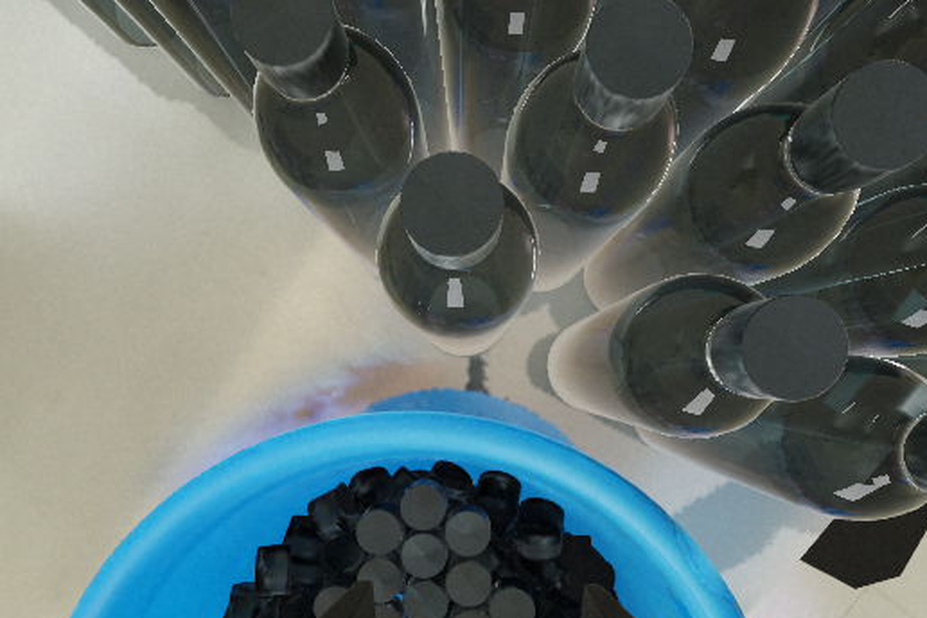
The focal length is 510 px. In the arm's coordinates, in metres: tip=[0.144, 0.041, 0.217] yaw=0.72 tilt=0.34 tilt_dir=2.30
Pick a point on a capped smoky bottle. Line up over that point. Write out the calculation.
Capped smoky bottle: at (626, 379)
Going straight down, the gripper lands at: (477, 463)
Gap right in the image ≈ 0.054 m
Gap up in the image ≈ 0.045 m
Image right, in the arm's axes = (cos(yaw), sin(yaw)) = (cos(0.72), sin(0.72)) = (0.752, 0.659)
Image up, in the arm's axes = (-sin(yaw), cos(yaw)) = (-0.659, 0.752)
Move = gap right * image right + gap up * image up = 0.054 * (0.752, 0.659) + 0.045 * (-0.659, 0.752) = (0.011, 0.069) m
Target = tip + move = (0.144, 0.041) + (0.011, 0.069) = (0.155, 0.110) m
Length of the move = sqrt(0.011^2 + 0.069^2) = 0.070 m
Lined up before the move (within 0.02 m)? 0.070 >= 0.02, so no
